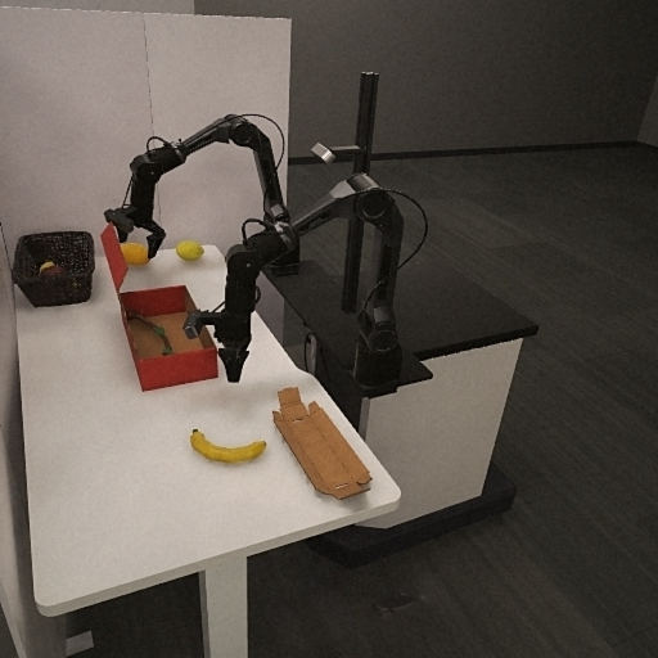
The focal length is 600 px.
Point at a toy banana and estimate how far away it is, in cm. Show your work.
Pixel: (246, 453)
Opposite edges: (190, 442), (261, 454)
Size in the image = √((261 - 190)² + (454 - 442)²) = 72 px
Physical size ≈ 13.2 cm
Distance = focal length × physical size / size in the image = 600 × 13.2 / 72 = 110.0 cm
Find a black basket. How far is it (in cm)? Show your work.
Pixel: (32, 285)
Opposite edges: (11, 269), (93, 269)
Size in the image = 93 - 11 = 82 px
Physical size ≈ 19.4 cm
Distance = focal length × physical size / size in the image = 600 × 19.4 / 82 = 142.0 cm
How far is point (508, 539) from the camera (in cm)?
192.0
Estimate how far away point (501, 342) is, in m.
1.556
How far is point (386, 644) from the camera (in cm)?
158.8
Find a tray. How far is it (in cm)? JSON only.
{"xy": [325, 450], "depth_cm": 112.7}
